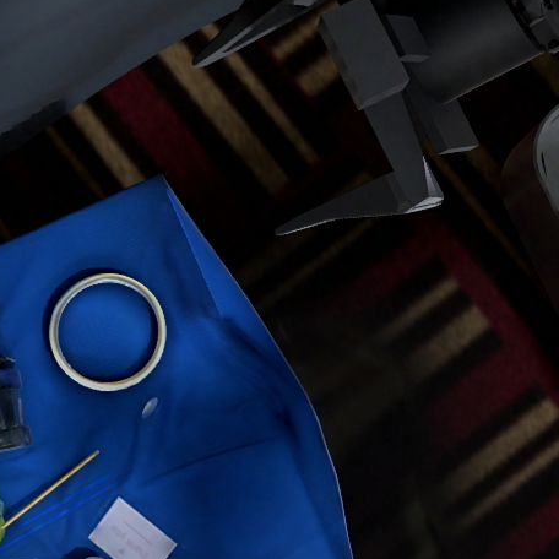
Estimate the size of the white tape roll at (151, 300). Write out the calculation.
Actual size ≈ 9.1 cm
Edges: (66, 373), (149, 290)
Apparent size = √((149 − 66)² + (373 − 290)²) = 117 px
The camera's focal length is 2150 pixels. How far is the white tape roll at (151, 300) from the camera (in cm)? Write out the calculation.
Distance from the camera = focal length × actual size / apparent size = 2150 × 9.1 / 117 = 167.2 cm
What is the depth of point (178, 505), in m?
1.657
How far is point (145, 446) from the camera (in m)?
1.663
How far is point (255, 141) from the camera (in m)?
1.987
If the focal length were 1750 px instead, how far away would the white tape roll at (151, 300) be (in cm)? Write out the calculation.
Distance from the camera = focal length × actual size / apparent size = 1750 × 9.1 / 117 = 136.1 cm
